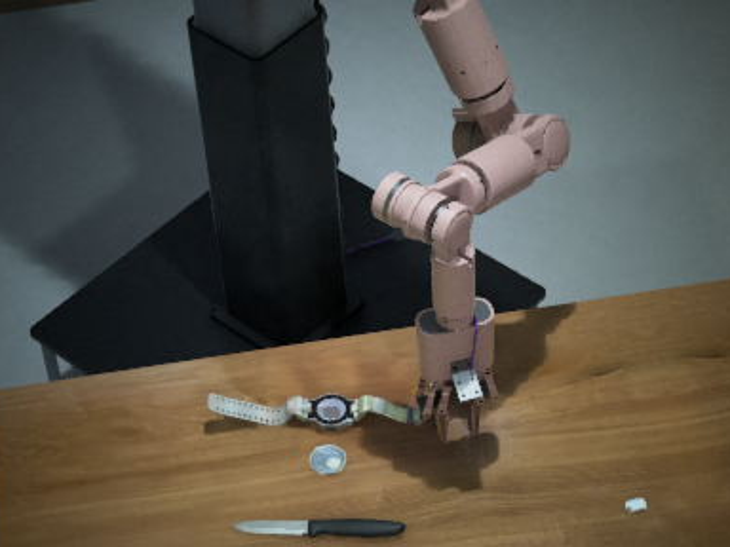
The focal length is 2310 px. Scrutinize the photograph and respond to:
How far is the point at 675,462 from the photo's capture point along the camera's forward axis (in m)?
2.733

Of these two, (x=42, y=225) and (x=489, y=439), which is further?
(x=42, y=225)

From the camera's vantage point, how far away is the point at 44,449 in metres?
2.799

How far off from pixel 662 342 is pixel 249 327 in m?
0.826

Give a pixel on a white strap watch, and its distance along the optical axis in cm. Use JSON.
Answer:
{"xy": [335, 414], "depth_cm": 279.1}

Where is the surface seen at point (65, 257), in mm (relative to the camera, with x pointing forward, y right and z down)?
(4085, -530, -29)

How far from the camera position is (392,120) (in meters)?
4.294

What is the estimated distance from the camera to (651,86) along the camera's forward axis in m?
4.322

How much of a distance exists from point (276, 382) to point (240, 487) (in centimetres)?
16.9

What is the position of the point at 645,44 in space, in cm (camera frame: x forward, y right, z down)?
(440.8, 53.5, -43.7)

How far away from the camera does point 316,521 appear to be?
268.6 centimetres

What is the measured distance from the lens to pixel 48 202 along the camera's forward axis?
13.739ft

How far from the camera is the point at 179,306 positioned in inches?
139.62

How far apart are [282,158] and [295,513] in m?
0.660

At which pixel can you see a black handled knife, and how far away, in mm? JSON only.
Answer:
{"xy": [364, 528], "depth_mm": 2673}

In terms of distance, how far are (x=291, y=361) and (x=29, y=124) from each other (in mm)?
1608

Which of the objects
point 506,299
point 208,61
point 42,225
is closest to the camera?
point 208,61

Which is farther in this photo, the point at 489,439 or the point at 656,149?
the point at 656,149

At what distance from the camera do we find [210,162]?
129.29 inches
